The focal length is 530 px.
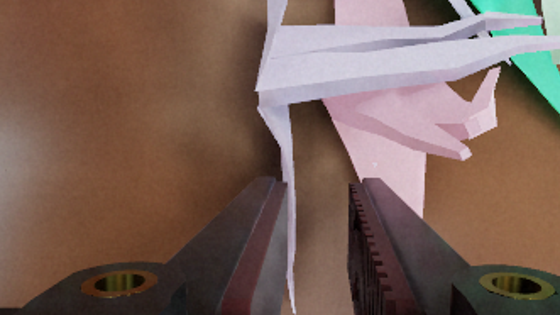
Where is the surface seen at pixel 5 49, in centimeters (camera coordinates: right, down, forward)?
(-6.2, -2.4, 12.7)

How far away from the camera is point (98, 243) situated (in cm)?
13.5

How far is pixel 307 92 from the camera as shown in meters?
0.109

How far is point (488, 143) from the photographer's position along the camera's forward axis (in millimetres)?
146

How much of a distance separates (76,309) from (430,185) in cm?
12.1

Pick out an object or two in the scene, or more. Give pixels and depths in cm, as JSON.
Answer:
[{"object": "lavender crane", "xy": [367, 61], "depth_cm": 11.3}]

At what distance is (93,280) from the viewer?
4.6cm

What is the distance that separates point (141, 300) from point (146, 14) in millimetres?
101

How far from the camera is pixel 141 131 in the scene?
0.133 m

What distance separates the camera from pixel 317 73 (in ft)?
0.365

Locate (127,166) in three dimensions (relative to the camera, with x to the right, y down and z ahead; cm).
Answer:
(-3.7, 0.2, 13.4)

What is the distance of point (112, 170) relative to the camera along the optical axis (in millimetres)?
133

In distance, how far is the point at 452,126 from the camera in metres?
0.082
